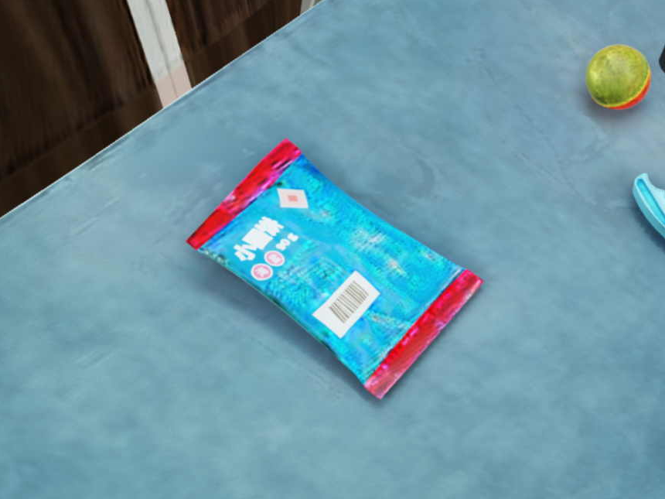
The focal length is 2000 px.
Report the depth value at the surface at (352,482). No need to be exact.
roughly 1.3 m

How far do you reckon the surface at (629,463) is from the surface at (22,401)? No need to be exact.
roughly 0.4 m

The surface at (22,401) and the surface at (73,0): which is further from the camera?
the surface at (73,0)

How far is the surface at (60,114) away from the surface at (526,371)? No need to be exact.
roughly 0.7 m

dist the surface at (612,486) to the surface at (73,0)? No need to be exact.
roughly 0.7 m

The surface at (60,114) vs the surface at (629,463), which is nearer the lens?
the surface at (629,463)

How far does the camera sit from the surface at (526,371)? No need to be exact.
roughly 1.4 m

How far into the scene is the surface at (612,486), counting from the camera? No need to be exact.
roughly 1.3 m

